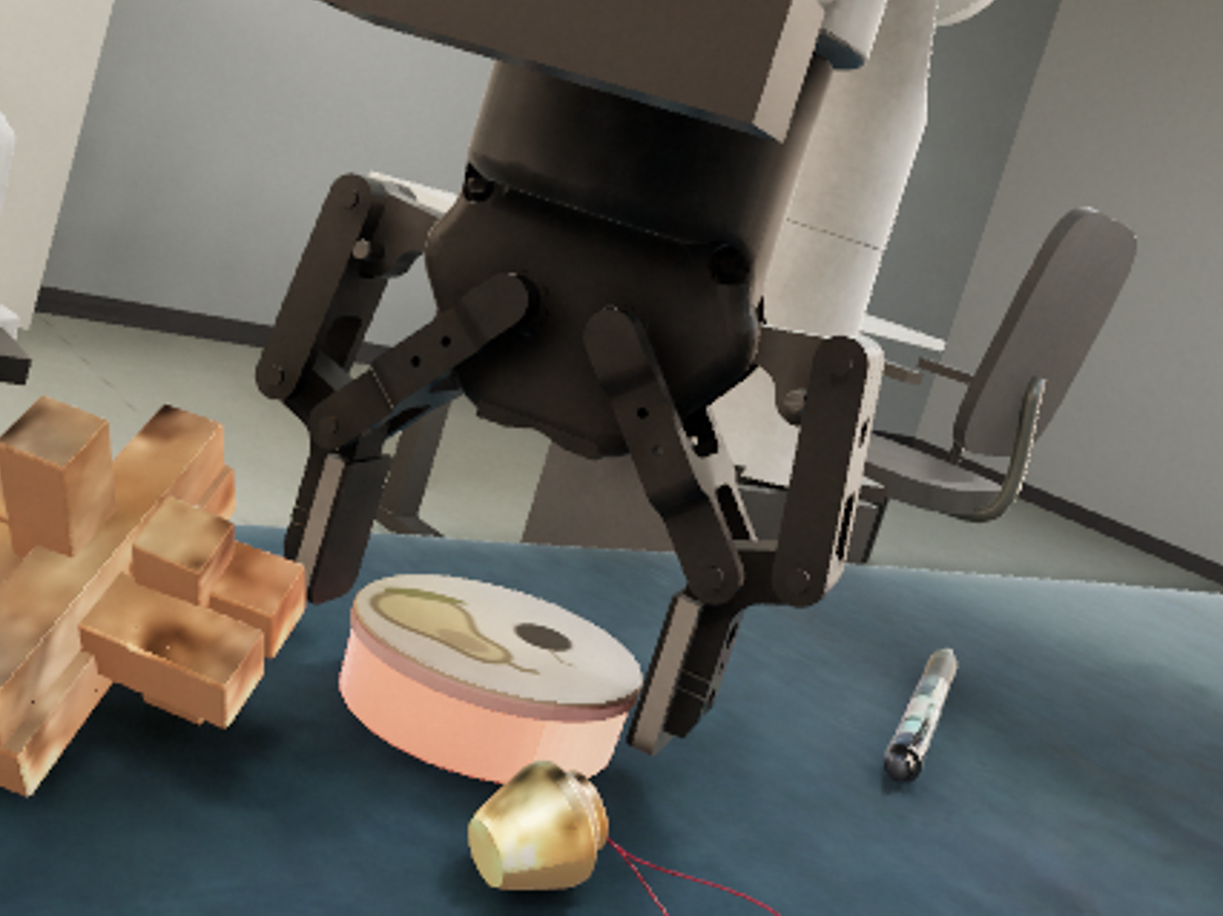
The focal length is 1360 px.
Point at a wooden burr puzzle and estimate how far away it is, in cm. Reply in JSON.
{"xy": [27, 549], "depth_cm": 24.7}
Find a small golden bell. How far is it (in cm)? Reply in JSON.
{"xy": [541, 845], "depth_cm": 24.9}
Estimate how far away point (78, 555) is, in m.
0.245
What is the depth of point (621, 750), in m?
0.336
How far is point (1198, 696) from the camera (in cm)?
57.4
